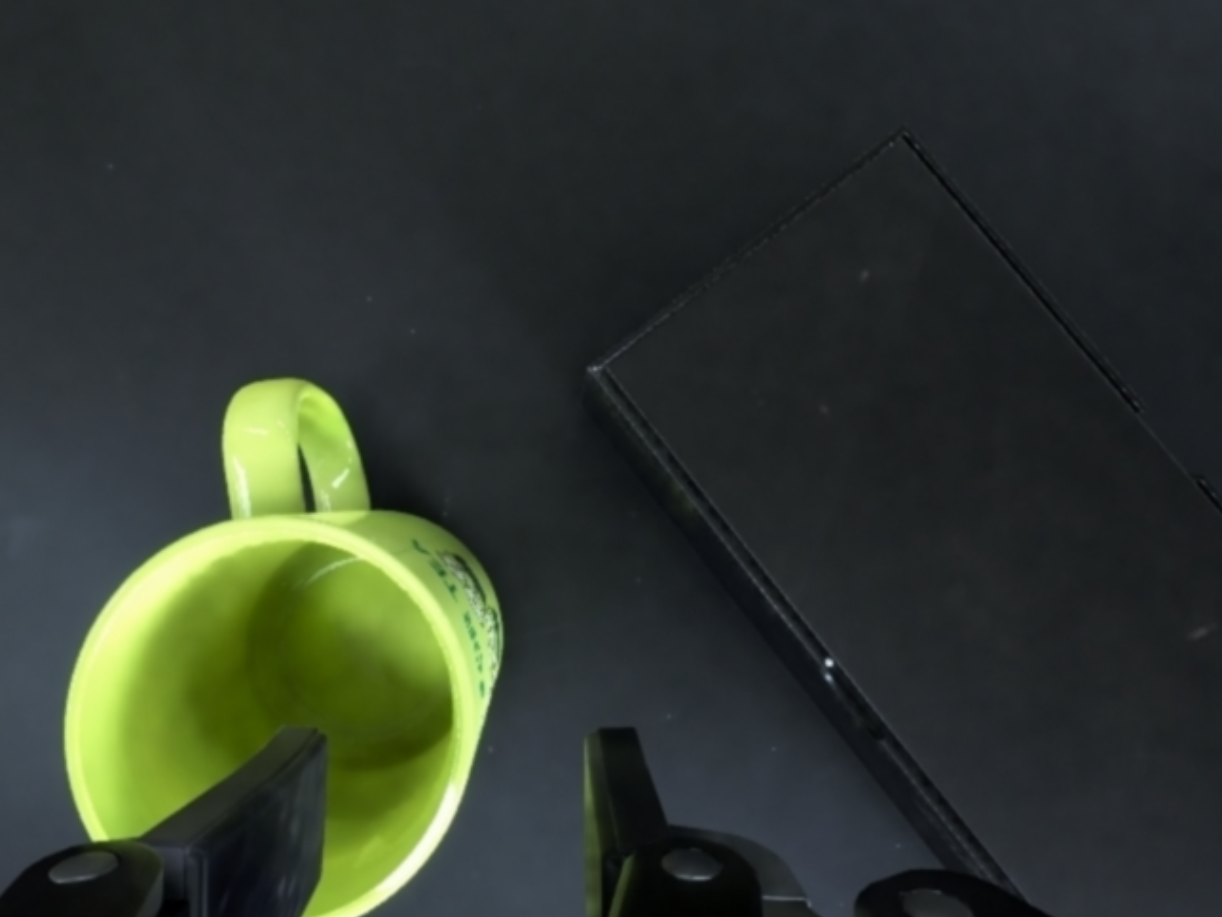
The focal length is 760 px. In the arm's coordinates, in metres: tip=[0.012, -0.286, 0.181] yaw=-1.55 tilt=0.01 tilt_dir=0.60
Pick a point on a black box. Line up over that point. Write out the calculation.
Black box: pixel (731, 551)
Spot straight below the gripper: (515, 624)
Gap right in the picture ≈ 0.055 m
Gap up in the picture ≈ 0.030 m
Picture right, in the arm's axes = (cos(yaw), sin(yaw)) = (cos(-1.55), sin(-1.55)) = (0.021, -1.000)
Picture up, in the arm's axes = (-sin(yaw), cos(yaw)) = (1.000, 0.021)
Move = gap right * picture right + gap up * picture up = 0.055 * (0.021, -1.000) + 0.030 * (1.000, 0.021) = (0.031, -0.054) m
Goal = tip + move = (0.012, -0.286) + (0.031, -0.054) = (0.043, -0.340) m
Distance to move = sqrt(0.031^2 + (-0.054)^2) = 0.062 m
Lined up already (within 0.02 m)? 0.062 >= 0.02, so no
